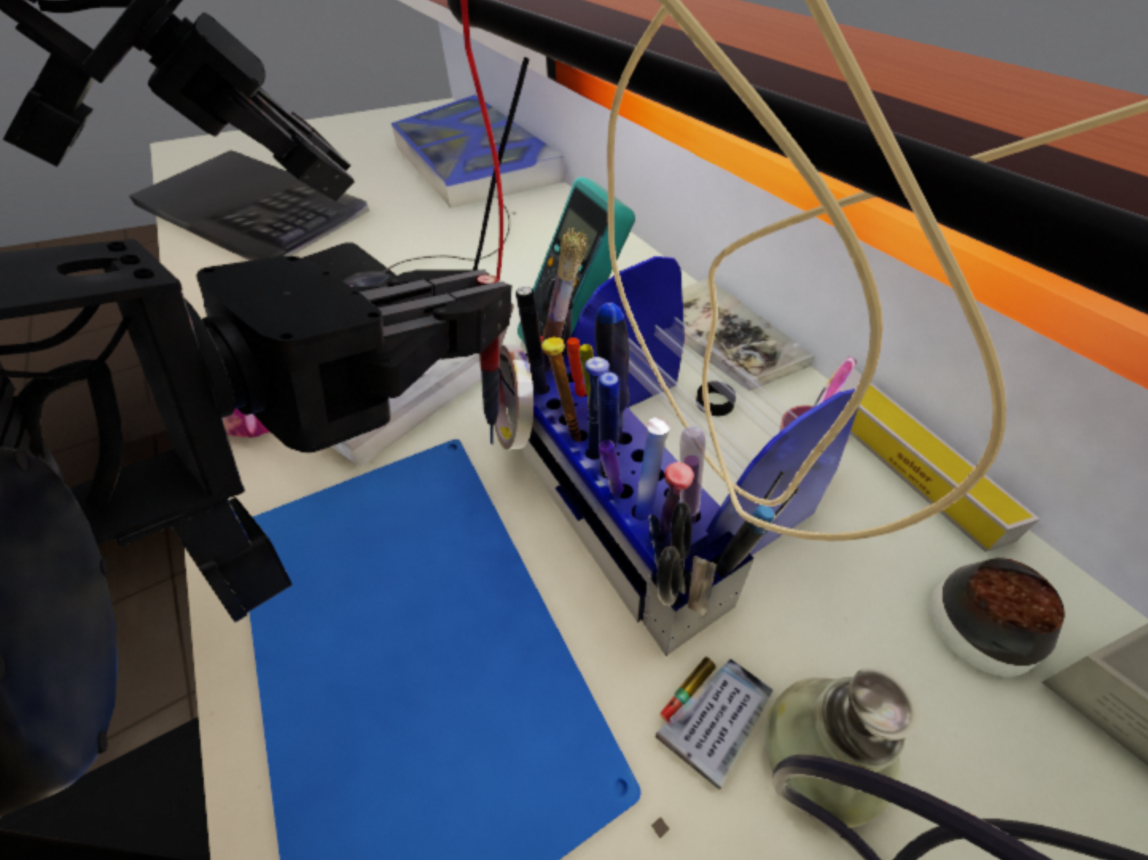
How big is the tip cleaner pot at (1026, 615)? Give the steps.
Real size ≈ 8.0 cm
Opposite edges: (957, 653), (1042, 576)
Size in pixels = √((1042 − 957)² + (653 − 576)²) = 115 px
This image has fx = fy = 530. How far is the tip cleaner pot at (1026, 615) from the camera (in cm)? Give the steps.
Distance = focal length × real size / size in pixels = 530 × 8.0 / 115 = 36.9 cm
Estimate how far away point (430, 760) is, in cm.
33.0
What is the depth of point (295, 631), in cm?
38.3
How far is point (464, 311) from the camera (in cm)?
26.9
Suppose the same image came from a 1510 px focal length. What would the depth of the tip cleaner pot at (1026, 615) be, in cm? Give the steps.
Distance = focal length × real size / size in pixels = 1510 × 8.0 / 115 = 105.0 cm
